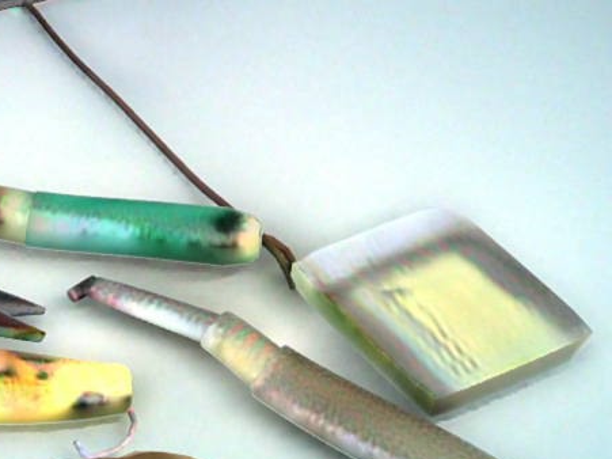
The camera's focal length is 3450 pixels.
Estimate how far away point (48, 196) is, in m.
0.987
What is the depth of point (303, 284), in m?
0.980
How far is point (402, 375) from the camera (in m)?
0.951
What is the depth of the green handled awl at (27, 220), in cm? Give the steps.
Actual size ~ 1.6 cm
Endpoints: (25, 245), (30, 191)
Size in pixels = sqrt((30 - 25)**2 + (245 - 191)**2) = 54 px
Depth = focal length * actual size / size in pixels = 3450 * 1.6 / 54 = 102.2 cm
